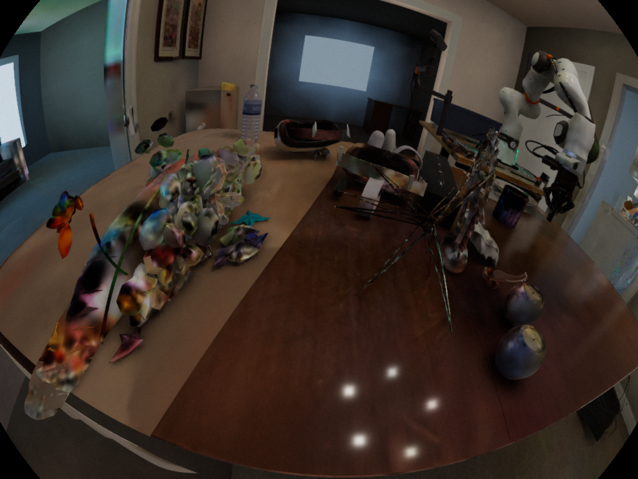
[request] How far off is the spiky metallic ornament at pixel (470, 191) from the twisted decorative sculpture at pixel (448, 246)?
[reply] 9.2 inches
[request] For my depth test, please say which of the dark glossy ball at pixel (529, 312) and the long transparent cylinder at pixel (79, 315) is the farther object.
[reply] The dark glossy ball
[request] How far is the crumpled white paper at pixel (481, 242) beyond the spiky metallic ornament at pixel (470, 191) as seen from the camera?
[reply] 8.2 inches
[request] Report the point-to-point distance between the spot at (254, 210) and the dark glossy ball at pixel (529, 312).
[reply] 18.2 inches
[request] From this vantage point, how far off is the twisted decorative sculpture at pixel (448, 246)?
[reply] 15.1 inches
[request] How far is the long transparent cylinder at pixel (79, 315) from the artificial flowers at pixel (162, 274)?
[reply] 4.7 inches
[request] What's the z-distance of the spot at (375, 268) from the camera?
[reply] 13.9 inches
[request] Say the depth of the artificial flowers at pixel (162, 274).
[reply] 8.7 inches
